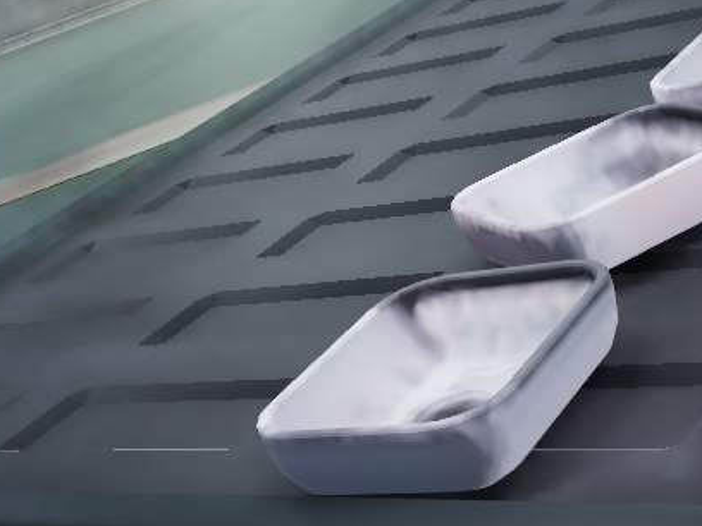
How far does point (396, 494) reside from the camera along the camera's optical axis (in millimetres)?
186

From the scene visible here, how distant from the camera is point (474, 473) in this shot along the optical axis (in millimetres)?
174

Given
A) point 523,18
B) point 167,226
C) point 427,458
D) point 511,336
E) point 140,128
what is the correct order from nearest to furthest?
point 427,458 → point 511,336 → point 167,226 → point 523,18 → point 140,128

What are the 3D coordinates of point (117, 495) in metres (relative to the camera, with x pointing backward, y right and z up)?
(-0.205, -0.030, -0.030)

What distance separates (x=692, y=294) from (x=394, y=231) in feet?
0.28

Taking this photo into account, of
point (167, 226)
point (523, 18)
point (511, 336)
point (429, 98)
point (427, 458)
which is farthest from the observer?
point (523, 18)

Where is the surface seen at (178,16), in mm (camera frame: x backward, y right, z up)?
(-747, -81, 116)

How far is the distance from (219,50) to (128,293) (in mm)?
313

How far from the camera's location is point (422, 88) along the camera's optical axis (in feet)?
1.25

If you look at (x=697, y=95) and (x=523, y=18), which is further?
(x=523, y=18)

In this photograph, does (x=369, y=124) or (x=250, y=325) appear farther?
(x=369, y=124)

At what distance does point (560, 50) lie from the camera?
0.37 m

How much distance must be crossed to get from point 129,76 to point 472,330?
0.43 metres

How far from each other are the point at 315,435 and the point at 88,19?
716 millimetres

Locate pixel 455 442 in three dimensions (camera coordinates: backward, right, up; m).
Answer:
(-0.172, 0.011, -0.020)

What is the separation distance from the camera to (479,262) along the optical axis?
0.25 metres

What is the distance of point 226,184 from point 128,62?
0.31 meters

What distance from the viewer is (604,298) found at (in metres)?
0.19

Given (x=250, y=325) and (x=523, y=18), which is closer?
(x=250, y=325)

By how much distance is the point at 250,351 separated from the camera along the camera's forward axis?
0.25 metres

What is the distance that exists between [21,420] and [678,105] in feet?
0.39

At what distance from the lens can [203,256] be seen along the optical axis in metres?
0.32

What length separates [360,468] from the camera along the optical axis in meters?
0.18
